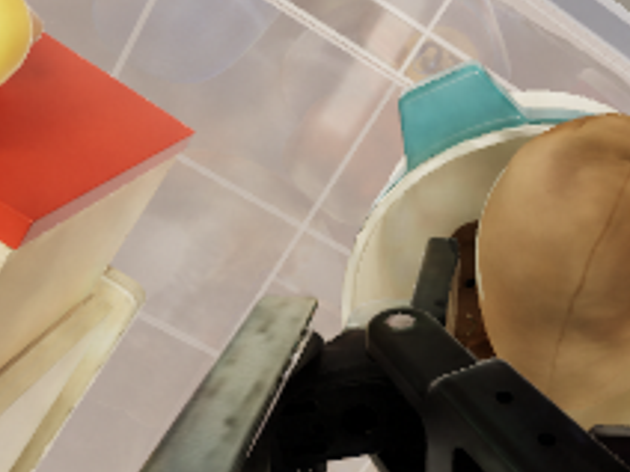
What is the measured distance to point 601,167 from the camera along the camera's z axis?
0.12 metres

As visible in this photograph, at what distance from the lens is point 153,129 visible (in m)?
0.24

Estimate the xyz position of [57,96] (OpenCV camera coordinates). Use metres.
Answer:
(-0.074, -0.044, 0.222)

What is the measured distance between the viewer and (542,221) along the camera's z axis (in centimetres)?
13.1

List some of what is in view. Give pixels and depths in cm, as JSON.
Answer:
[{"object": "light brown oval toy", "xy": [598, 227], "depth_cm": 12.2}]

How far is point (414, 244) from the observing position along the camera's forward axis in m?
0.26

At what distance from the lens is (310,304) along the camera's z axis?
11.3 centimetres

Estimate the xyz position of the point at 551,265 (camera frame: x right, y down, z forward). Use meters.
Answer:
(0.050, 0.007, 0.132)

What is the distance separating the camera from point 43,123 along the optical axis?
0.680 feet

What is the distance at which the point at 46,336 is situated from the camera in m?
0.27

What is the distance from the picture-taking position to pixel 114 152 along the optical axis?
0.701 ft
